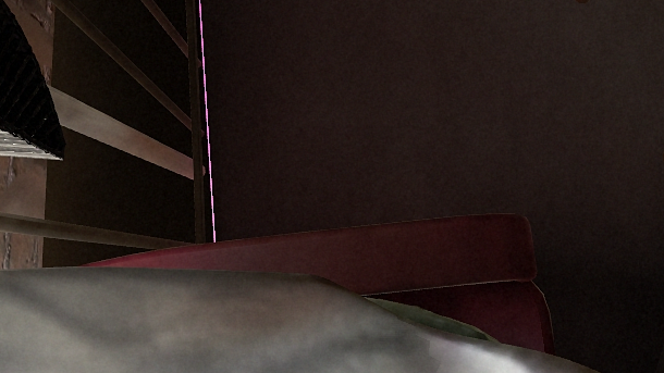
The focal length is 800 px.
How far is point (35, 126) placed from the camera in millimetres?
173

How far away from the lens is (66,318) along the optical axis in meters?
0.218

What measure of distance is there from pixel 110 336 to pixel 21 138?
0.232 feet

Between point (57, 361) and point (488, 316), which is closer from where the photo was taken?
point (57, 361)

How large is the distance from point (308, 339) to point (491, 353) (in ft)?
0.157

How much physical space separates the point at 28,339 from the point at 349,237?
347 millimetres

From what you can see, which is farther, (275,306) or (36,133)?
(275,306)

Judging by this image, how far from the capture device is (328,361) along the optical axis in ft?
0.686

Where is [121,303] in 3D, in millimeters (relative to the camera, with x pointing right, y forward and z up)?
(-57, 217, -32)

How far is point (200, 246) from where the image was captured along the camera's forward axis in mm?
559

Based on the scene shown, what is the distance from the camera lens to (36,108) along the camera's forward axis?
172 mm

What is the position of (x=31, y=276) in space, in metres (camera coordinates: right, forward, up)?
(-0.083, 0.221, -0.025)

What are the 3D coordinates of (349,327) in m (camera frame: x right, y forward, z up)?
(0.005, 0.211, -0.037)

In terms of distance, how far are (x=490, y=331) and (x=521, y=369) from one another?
450mm

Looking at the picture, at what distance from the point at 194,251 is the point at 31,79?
1.298ft

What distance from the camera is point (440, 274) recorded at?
1.785ft

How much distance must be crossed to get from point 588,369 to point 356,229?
1.153ft

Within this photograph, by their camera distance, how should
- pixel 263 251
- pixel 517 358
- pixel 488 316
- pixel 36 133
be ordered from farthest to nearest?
pixel 488 316 > pixel 263 251 > pixel 517 358 > pixel 36 133

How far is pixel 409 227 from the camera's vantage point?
0.550 meters

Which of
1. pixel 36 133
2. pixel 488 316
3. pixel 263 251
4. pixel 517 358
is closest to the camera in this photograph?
pixel 36 133

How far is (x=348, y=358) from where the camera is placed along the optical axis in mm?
209

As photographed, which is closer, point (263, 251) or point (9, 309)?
point (9, 309)

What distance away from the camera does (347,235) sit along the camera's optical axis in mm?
551
